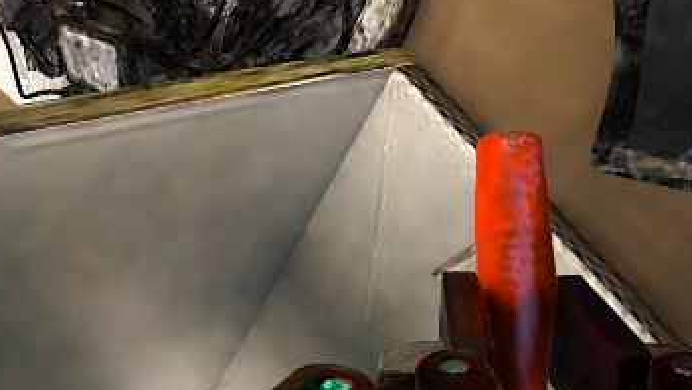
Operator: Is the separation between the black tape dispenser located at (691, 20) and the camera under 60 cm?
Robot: Yes.
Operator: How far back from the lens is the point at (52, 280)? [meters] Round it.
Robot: Seen from the camera, the point at (52, 280) lies at a depth of 0.34 m.
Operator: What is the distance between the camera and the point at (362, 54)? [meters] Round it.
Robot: The point at (362, 54) is at a depth of 0.38 m.
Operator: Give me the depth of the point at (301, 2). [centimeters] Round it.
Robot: The camera sees the point at (301, 2) at a depth of 42 cm.
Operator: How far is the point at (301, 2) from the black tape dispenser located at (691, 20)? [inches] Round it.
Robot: The Euclidean distance from the point at (301, 2) to the black tape dispenser located at (691, 20) measures 9 in.
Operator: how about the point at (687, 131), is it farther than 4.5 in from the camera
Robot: Yes.
